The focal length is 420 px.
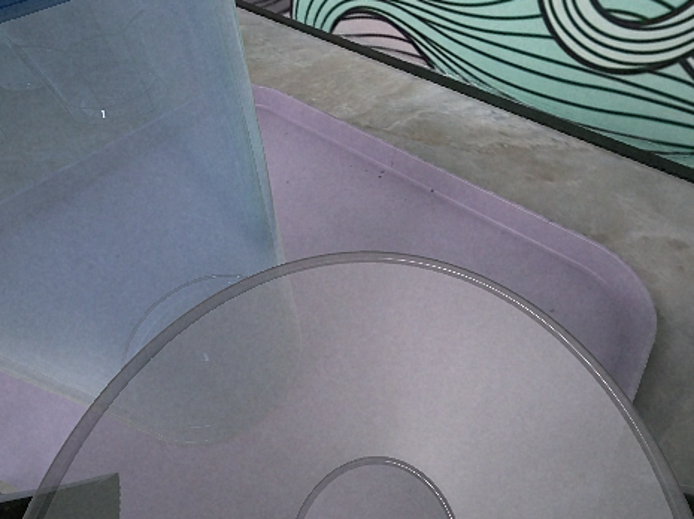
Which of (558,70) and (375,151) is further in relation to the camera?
(558,70)

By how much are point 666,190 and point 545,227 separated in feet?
0.29

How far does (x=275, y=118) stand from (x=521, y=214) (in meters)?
0.16

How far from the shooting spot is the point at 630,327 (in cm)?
15.9

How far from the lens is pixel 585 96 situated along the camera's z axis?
0.862 feet

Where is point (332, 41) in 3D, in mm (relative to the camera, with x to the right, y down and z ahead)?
(-12, -190, 353)

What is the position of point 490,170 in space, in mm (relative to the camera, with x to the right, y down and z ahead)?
(81, -50, 226)

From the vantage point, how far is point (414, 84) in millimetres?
282

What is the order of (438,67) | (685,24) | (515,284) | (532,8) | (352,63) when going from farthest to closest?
(438,67) > (352,63) > (532,8) > (685,24) > (515,284)

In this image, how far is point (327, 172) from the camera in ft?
0.75

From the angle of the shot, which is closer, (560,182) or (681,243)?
(681,243)

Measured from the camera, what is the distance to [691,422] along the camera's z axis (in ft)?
0.47

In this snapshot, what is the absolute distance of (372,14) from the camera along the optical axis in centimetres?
33.2

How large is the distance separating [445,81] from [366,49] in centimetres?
7.9

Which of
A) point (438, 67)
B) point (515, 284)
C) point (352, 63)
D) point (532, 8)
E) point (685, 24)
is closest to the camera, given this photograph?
point (515, 284)

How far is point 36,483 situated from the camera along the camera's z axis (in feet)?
0.50

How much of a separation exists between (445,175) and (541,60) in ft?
0.46

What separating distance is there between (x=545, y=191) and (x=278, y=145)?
0.15 m

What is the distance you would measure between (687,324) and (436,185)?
12.5cm

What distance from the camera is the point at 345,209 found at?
21.2cm

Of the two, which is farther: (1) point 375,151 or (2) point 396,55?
(2) point 396,55

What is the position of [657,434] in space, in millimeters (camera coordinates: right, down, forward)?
(110, 62, 143)

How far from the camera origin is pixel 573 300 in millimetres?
171
